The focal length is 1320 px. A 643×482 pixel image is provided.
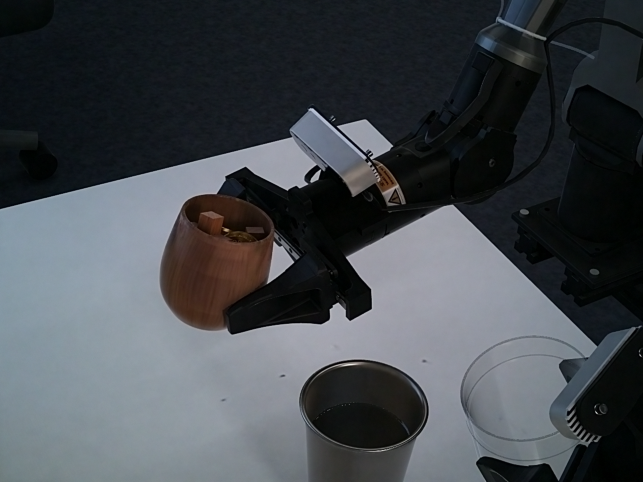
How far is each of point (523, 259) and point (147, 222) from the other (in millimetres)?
1305

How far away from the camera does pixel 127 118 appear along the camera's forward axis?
107.66 inches

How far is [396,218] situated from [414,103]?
1914 mm

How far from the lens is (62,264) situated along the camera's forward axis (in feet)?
3.95

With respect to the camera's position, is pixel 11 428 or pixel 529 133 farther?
pixel 529 133

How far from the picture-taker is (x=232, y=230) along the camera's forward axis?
95.2 centimetres

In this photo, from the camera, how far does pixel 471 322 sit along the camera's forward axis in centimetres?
118.1

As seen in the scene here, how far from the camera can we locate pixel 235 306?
90.0 centimetres

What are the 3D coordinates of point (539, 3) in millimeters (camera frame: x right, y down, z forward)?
(160, -174, 966)

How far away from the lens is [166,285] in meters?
0.91

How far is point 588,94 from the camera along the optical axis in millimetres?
1182

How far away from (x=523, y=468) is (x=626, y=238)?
497 millimetres

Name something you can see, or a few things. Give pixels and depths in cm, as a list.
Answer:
- chair (29, 154): 251.5 cm
- silver metal cup (366, 443): 93.5 cm
- reddish-brown wooden block (207, 219): 89.4 cm

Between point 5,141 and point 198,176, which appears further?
point 5,141

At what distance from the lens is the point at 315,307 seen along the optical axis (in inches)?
36.56

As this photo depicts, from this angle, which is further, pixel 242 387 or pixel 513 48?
pixel 242 387

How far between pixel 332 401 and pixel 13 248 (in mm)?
407

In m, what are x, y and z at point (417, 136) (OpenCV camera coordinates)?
(0.073, -0.080, 1.008)
